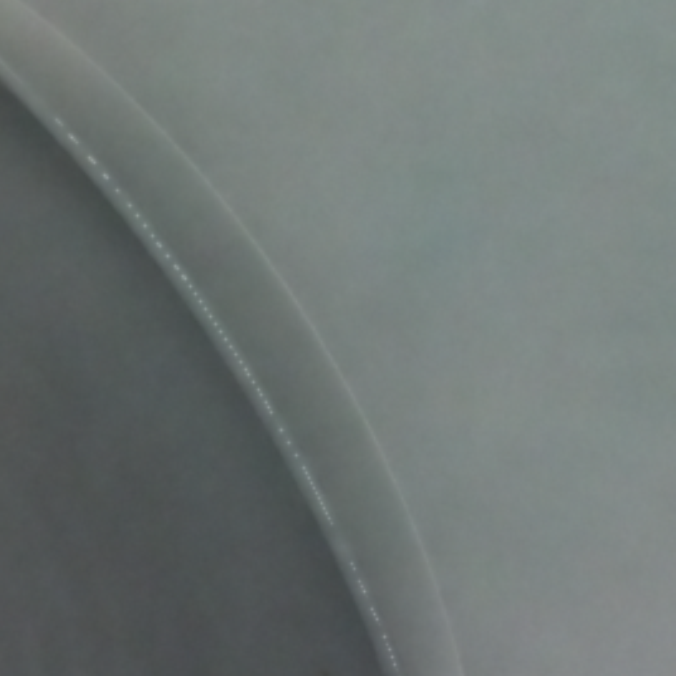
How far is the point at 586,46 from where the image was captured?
0.598 feet

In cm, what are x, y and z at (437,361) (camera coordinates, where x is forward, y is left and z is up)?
(22.6, -2.3, -0.5)

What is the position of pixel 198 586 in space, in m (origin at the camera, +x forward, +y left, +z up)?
(0.107, 0.013, -0.024)

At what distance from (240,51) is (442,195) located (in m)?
0.055

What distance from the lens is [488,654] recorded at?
25.2cm

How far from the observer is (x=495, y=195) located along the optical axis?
0.204 m

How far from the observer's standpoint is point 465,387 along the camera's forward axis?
0.739 ft

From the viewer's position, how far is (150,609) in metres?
0.112

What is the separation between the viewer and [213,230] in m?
0.076

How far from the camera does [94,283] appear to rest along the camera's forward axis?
0.326ft

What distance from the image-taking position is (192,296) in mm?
68

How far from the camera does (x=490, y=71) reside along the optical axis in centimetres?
19.3

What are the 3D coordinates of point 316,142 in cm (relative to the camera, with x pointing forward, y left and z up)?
(21.8, 0.4, 4.3)

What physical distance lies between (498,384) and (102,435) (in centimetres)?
12.8

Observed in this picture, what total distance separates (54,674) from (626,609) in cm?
14.3
